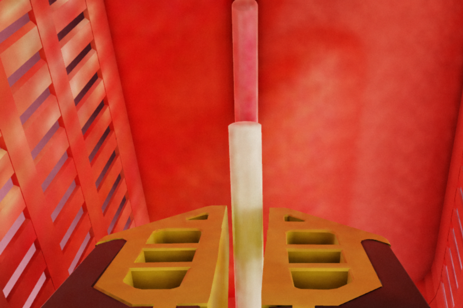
Prompt: Along the approach direction, how far is the pink tube at <243, 35> past the fingertips? Tell me briefly.
Response: 3.4 centimetres more.

Prompt: Lateral shift needed to align the end effector with the pink tube at <243, 35>? Answer in a sentence.
Response: I'd say 0.2 centimetres left.

